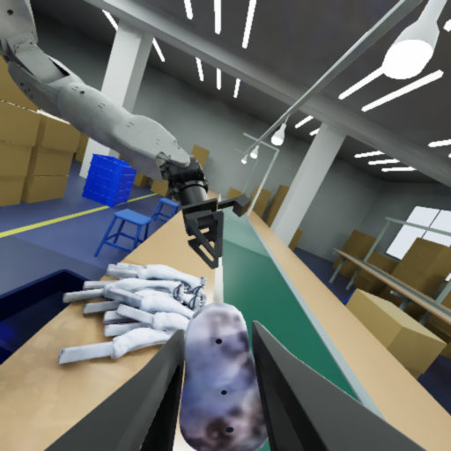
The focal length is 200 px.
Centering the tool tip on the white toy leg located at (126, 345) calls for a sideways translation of 0.186 metres to the left.
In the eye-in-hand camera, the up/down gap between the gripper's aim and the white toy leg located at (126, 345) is 0.258 metres down.
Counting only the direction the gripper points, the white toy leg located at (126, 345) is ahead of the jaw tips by 0.253 metres.
